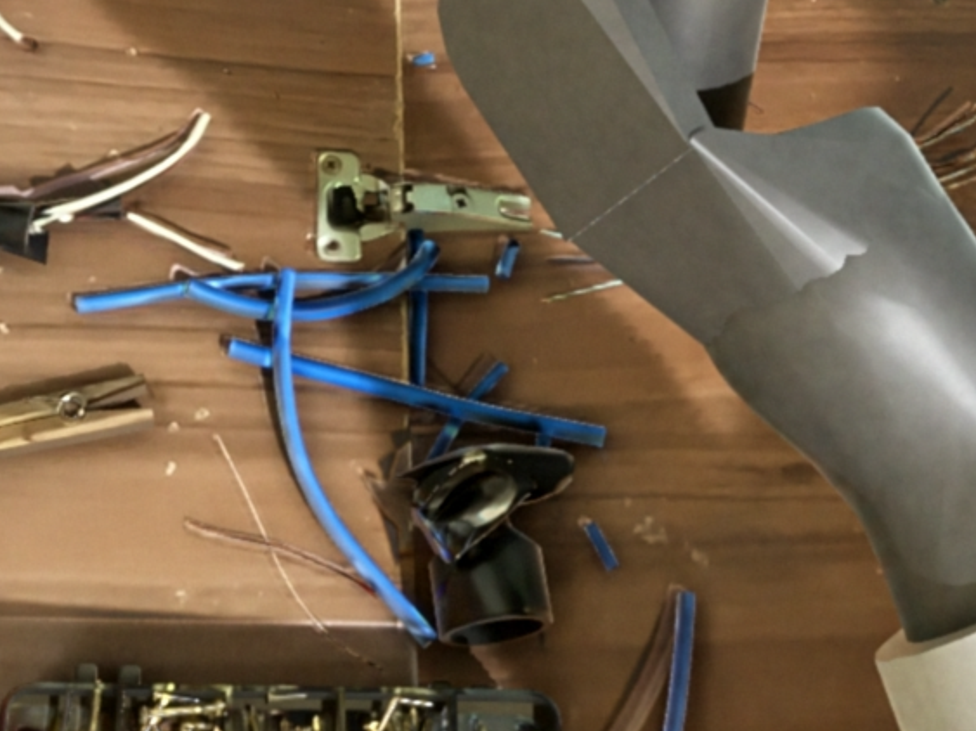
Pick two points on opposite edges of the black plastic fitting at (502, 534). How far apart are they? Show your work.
Actual size ≈ 6.4 cm
Opposite edges: (478, 445), (530, 635)
Size in the image = √((530 − 478)² + (635 − 445)²) = 197 px
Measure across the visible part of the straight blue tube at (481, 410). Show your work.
Actual size ≈ 11.0 cm
Opposite edges: (291, 366), (602, 439)
Size in the image = √((602 − 291)² + (439 − 366)²) = 319 px
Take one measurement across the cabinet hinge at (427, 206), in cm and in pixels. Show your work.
Actual size ≈ 8.0 cm
Opposite edges: (315, 206), (530, 206)
Size in the image = 530 − 315 = 215 px
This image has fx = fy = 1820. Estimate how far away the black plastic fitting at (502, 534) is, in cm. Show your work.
Distance from the camera = focal length × actual size / size in the image = 1820 × 6.4 / 197 = 59.1 cm
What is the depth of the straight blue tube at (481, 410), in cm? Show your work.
Distance from the camera = focal length × actual size / size in the image = 1820 × 11.0 / 319 = 62.8 cm
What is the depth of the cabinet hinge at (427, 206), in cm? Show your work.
Distance from the camera = focal length × actual size / size in the image = 1820 × 8.0 / 215 = 67.7 cm
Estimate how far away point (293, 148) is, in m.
0.664
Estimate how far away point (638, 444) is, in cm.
63.1
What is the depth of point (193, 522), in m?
0.596
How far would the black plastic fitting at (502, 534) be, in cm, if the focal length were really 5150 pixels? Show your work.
Distance from the camera = focal length × actual size / size in the image = 5150 × 6.4 / 197 = 167.3 cm
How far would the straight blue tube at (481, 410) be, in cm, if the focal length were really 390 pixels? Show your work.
Distance from the camera = focal length × actual size / size in the image = 390 × 11.0 / 319 = 13.4 cm
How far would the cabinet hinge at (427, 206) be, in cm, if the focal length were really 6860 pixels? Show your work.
Distance from the camera = focal length × actual size / size in the image = 6860 × 8.0 / 215 = 255.3 cm
